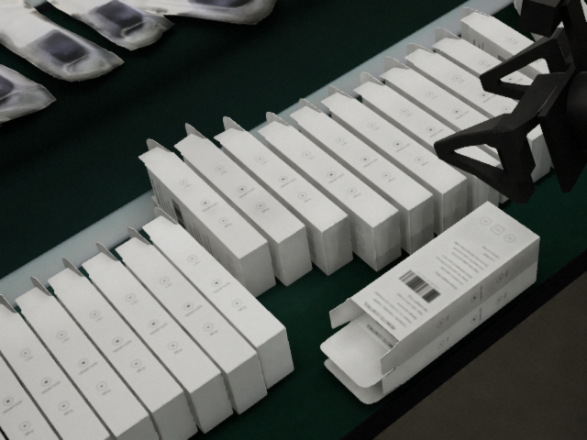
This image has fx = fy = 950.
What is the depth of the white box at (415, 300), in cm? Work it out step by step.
Actual size ≈ 20.0 cm
Edges: (333, 362), (521, 223)
Size in the image = √((521 − 333)² + (362 − 223)²) = 234 px
Distance = focal length × actual size ÷ size in the image = 950 × 20.0 ÷ 234 = 81.2 cm
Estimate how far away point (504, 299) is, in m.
0.822
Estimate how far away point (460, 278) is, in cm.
78.0
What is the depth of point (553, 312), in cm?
173.7
